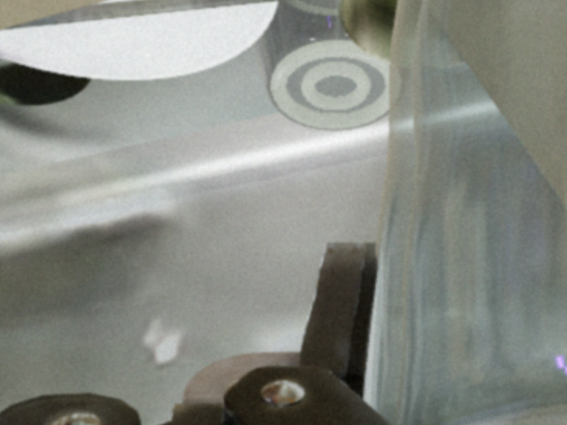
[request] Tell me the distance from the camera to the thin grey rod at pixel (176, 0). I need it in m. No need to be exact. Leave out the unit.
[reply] 0.52
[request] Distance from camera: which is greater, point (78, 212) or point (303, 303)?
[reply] point (78, 212)
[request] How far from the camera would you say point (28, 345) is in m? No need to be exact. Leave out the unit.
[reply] 0.85
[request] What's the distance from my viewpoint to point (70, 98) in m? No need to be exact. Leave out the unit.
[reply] 0.77
